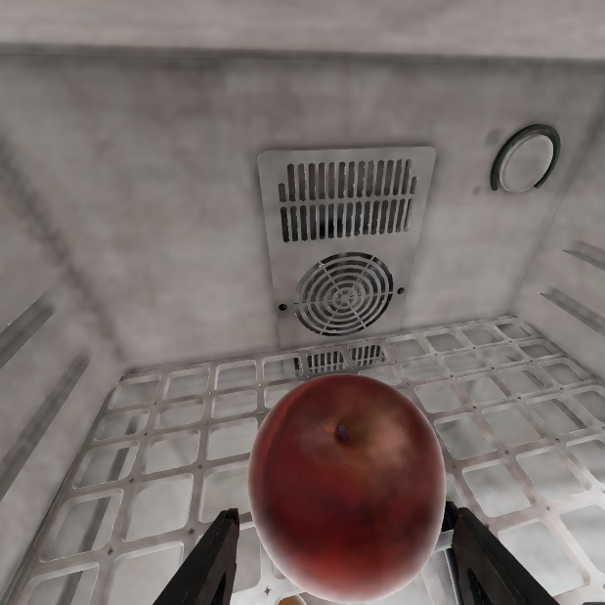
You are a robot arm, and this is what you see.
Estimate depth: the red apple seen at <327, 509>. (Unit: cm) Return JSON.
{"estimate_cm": 8.9}
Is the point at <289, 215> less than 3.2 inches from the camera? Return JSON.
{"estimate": false}
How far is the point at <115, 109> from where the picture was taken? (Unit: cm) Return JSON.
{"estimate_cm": 14.4}
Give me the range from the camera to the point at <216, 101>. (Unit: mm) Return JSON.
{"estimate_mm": 146}
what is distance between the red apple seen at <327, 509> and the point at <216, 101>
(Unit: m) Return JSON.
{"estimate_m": 0.180}
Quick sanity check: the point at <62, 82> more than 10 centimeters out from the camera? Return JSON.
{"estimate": true}
